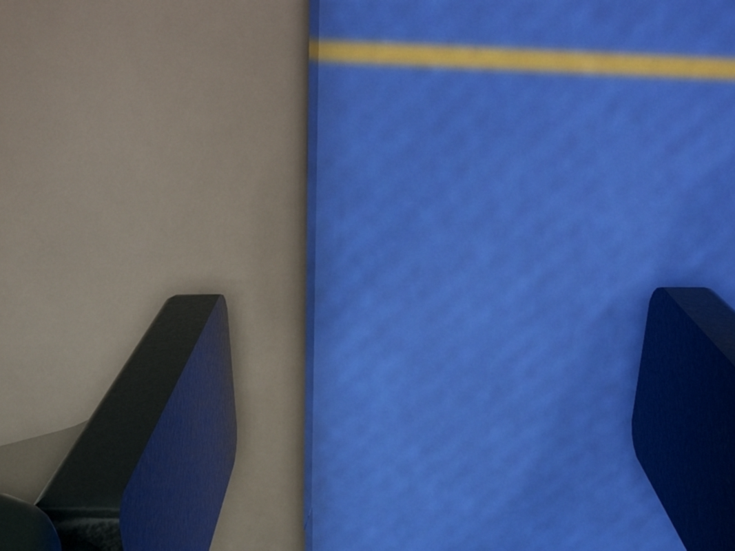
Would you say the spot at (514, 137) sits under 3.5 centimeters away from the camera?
Nope
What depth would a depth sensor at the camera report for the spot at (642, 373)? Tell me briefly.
It's roughly 8.7 centimeters from the lens.
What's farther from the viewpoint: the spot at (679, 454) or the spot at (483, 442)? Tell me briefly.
I'd go with the spot at (483, 442).
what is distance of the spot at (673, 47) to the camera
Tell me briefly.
Approximately 8.3 centimeters.
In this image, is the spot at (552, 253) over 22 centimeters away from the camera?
Nope
